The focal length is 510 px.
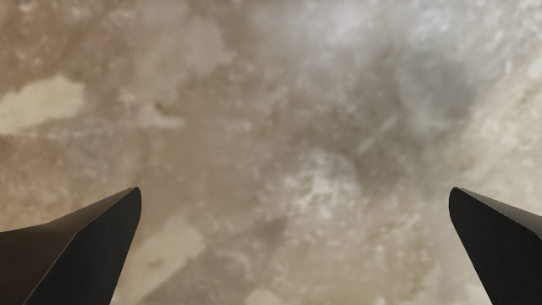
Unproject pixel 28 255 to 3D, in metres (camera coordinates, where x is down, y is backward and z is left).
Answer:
(0.014, -0.068, 0.033)

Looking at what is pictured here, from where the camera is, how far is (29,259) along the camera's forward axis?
6.7 centimetres

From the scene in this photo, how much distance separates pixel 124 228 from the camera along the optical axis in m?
0.097

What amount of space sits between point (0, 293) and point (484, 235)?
77 millimetres

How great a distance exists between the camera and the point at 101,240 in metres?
0.084

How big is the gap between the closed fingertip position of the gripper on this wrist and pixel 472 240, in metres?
0.037

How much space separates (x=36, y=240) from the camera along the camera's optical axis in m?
0.072

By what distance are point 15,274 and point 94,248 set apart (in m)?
0.018

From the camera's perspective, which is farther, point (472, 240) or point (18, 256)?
point (472, 240)

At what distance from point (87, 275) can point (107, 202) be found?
0.060 feet

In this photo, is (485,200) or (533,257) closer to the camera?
(533,257)

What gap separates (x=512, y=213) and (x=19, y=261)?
0.249ft

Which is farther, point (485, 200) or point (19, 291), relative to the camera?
point (485, 200)

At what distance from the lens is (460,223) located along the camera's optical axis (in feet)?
0.340

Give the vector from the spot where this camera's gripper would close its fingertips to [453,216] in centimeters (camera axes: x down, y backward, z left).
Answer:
(0.4, 0.5, -3.3)

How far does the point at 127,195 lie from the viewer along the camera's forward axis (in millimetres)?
100

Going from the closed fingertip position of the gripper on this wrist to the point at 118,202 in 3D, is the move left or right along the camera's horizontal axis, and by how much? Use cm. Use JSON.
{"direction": "left", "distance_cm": 3.3}

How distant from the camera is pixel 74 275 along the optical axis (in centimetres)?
7.3

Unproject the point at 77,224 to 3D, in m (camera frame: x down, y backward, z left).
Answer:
(0.011, -0.079, 0.030)

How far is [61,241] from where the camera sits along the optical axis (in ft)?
0.236

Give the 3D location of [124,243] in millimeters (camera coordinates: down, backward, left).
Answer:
(18, -98, 28)

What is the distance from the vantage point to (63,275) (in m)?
0.069
